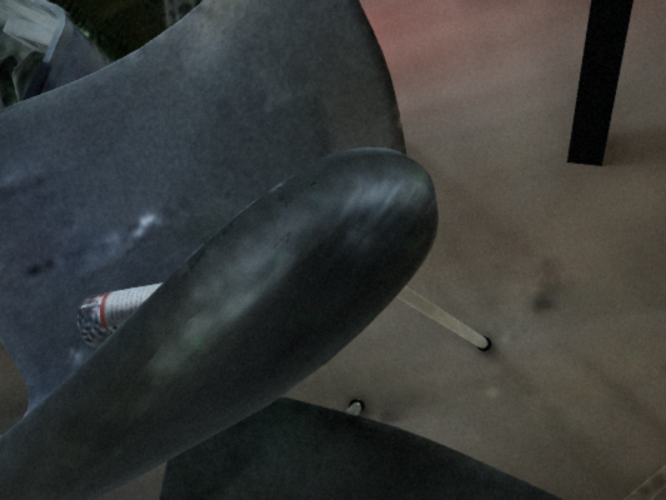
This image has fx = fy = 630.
Guess how far the chair near (173, 151) is from the lens. I need it in cm. No need to be exact. Say it as you would aloud.
sixty-nine centimetres
What's the z-distance of the spot at pixel (561, 151) from the camera in cm? No need to be exact. Say it as you would aloud.
ninety-seven centimetres
Where along the depth axis is the spot at pixel (63, 246), counting from the camera in cm? No need to be exact. Say it as you would aloud.
sixty-nine centimetres
